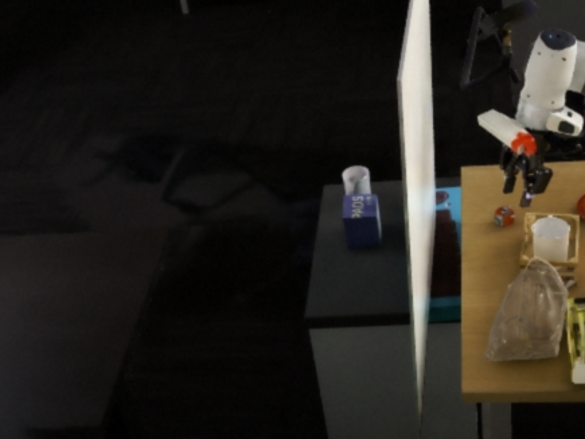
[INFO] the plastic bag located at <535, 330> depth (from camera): 159 cm
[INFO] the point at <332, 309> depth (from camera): 217 cm
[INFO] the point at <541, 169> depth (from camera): 181 cm
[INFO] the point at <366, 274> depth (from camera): 226 cm
